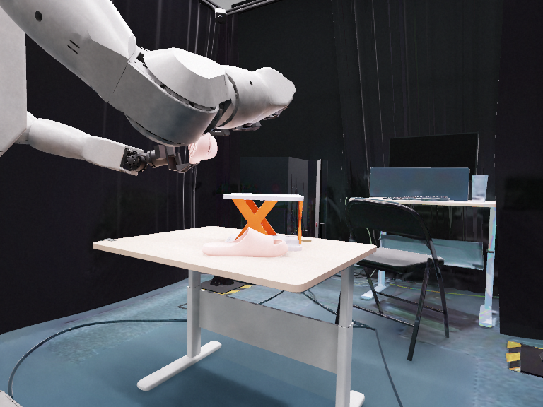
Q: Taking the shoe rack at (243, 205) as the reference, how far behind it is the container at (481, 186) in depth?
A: approx. 86 cm
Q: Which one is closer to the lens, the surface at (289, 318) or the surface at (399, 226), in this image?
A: the surface at (289, 318)
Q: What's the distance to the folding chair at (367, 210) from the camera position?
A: approx. 177 cm
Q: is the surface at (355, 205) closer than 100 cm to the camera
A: no
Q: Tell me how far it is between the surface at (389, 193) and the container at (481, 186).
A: approx. 55 cm
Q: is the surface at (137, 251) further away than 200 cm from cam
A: no
